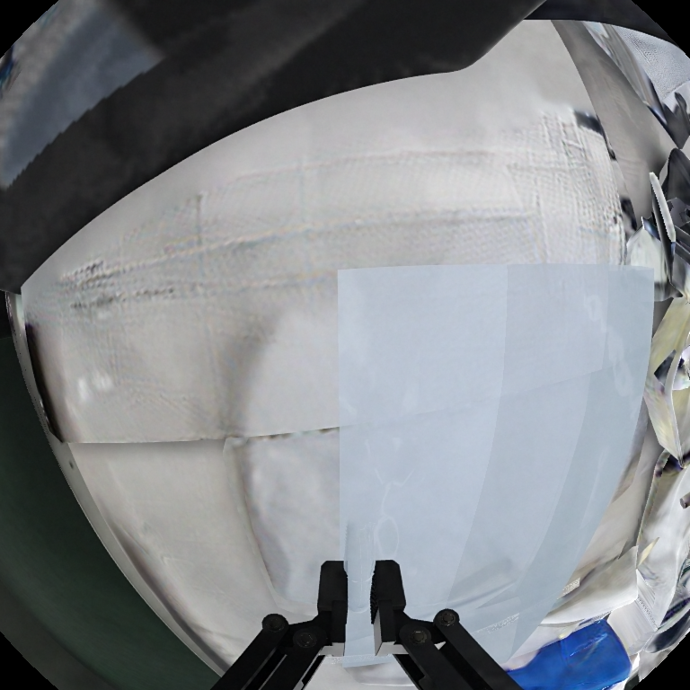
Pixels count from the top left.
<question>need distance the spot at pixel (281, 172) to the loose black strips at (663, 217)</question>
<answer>About 13.6cm.</answer>
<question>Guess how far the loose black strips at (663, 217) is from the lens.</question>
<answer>About 5.9cm.</answer>
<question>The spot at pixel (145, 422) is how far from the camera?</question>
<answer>About 10.4cm.</answer>
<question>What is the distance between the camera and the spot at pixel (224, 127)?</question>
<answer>About 8.1cm.</answer>
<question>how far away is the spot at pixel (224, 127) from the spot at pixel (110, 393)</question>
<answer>About 11.2cm.</answer>
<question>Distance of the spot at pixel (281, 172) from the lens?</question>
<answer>About 9.0cm.</answer>
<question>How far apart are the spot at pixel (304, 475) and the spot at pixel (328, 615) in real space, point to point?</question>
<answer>About 5.6cm.</answer>
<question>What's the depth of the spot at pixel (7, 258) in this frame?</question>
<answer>About 6.9cm.</answer>
